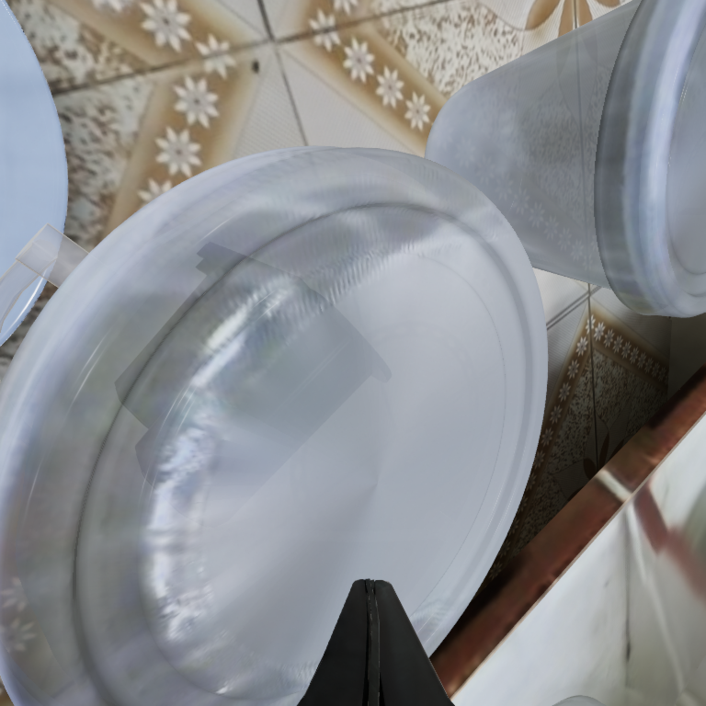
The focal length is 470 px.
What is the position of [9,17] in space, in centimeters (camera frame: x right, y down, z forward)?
(-11.8, -11.5, 16.0)

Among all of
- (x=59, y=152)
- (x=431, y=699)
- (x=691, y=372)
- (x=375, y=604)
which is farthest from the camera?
(x=691, y=372)

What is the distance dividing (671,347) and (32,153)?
743mm

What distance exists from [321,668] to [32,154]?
19.8cm

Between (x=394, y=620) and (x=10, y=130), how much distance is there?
20.4 centimetres

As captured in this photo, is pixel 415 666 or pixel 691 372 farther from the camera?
pixel 691 372

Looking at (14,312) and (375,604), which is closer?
(375,604)

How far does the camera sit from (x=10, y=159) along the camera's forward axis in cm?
17.2

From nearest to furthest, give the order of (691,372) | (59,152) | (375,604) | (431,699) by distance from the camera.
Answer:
(431,699)
(375,604)
(59,152)
(691,372)

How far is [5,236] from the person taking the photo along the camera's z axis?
0.579ft

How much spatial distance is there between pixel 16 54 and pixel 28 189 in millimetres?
45

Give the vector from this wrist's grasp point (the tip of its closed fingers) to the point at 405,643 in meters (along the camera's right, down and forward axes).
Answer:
(0.005, -0.008, -0.022)

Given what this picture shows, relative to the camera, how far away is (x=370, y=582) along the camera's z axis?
0.287 ft

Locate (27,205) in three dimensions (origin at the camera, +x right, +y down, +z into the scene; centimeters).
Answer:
(-12.4, -5.6, 17.7)

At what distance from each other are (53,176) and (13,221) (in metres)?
0.023

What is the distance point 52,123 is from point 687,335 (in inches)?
28.52

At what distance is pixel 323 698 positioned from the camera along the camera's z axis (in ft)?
0.182

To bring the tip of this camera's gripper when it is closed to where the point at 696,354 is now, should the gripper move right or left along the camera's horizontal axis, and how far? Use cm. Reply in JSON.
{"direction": "right", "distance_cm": 46.0}

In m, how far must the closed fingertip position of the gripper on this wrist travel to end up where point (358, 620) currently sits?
0.017

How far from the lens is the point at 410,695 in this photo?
0.185 ft

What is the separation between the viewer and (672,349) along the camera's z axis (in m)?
0.652

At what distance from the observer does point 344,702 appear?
0.055m

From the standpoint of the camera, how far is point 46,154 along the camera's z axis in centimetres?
17.5

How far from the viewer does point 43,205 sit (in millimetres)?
179

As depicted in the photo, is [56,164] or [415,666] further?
[56,164]

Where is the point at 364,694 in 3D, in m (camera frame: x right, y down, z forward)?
(0.001, 0.041, 0.056)

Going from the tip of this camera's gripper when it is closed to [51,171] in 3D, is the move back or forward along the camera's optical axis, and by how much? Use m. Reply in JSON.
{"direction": "forward", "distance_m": 0.087}
